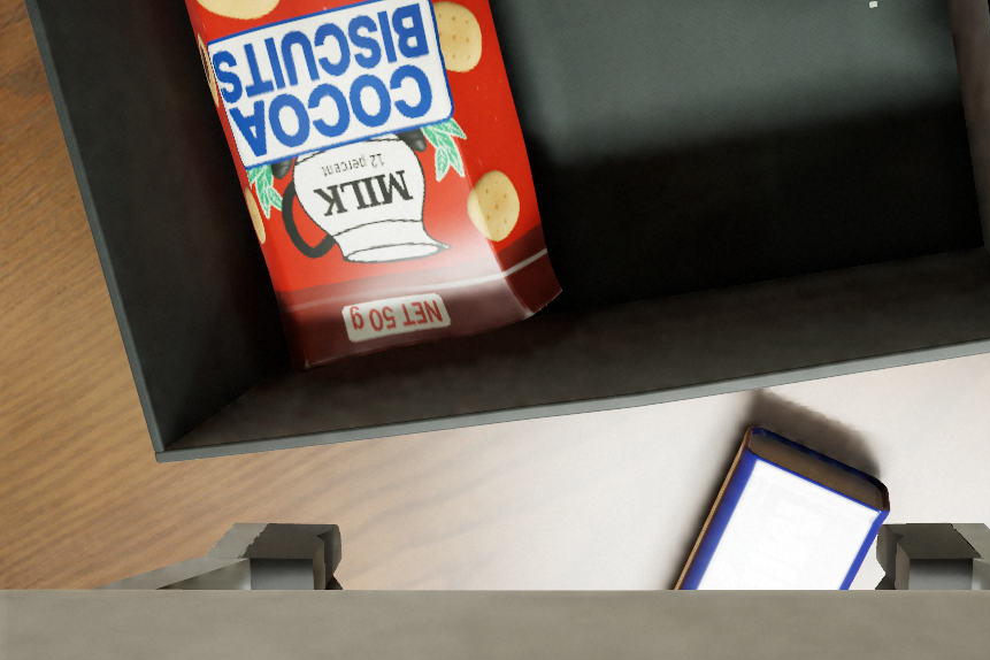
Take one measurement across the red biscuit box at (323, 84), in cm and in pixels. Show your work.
True size ≈ 7.0 cm
Edge pixels: (217, 111), (498, 41)
Size in the image = √((498 − 217)² + (111 − 41)²) = 290 px
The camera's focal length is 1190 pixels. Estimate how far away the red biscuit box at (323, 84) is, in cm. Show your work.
Distance = focal length × true size / size in the image = 1190 × 7.0 / 290 = 28.7 cm
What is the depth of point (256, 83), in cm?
27.7
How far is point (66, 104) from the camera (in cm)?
25.3
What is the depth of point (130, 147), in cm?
27.4
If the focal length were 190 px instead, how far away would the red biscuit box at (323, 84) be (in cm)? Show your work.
Distance = focal length × true size / size in the image = 190 × 7.0 / 290 = 4.6 cm
